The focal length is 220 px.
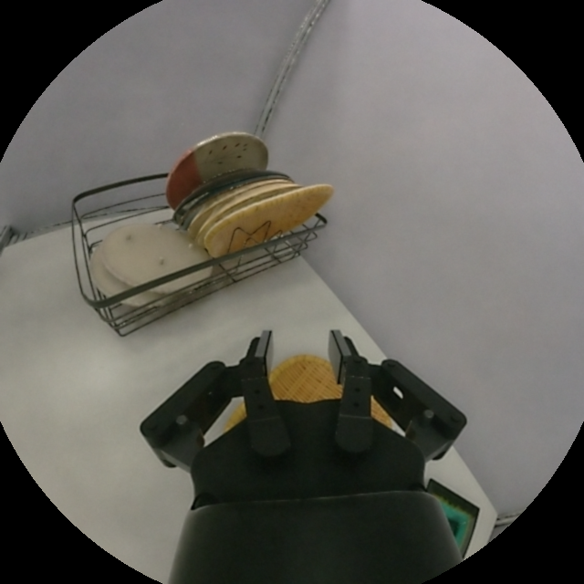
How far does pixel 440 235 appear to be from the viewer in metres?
0.28

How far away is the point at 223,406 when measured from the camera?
0.10m

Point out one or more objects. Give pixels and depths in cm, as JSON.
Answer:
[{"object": "dark wire dish rack", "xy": [119, 297], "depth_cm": 15.2}, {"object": "dark round plate", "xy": [250, 174], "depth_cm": 26.5}]

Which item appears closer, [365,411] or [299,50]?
[365,411]

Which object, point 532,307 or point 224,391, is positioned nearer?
point 224,391

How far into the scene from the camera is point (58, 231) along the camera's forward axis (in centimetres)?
26.8

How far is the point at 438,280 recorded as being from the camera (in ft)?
0.96

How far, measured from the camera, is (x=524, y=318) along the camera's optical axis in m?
0.19

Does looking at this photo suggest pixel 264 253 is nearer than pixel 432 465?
No

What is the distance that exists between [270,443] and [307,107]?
0.59 meters

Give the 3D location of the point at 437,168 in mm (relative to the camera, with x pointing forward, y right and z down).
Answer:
(247, 223, -189)

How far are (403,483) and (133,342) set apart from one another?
30.7 cm

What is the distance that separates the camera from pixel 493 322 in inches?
9.04

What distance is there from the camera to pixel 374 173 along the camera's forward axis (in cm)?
33.2

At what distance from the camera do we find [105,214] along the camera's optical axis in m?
0.38

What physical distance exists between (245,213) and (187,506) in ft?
1.08

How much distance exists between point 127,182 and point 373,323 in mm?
524

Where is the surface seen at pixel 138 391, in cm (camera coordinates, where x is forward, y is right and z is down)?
(19.6, -18.1, 11.6)
